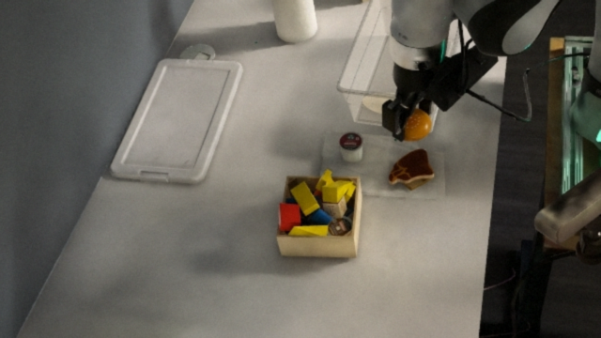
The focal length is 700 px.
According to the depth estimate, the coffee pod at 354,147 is 1.3 m from the camera.
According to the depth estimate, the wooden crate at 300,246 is 1.2 m from the camera.
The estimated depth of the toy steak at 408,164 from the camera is 1.3 m.
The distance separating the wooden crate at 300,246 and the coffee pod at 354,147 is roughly 0.2 m.
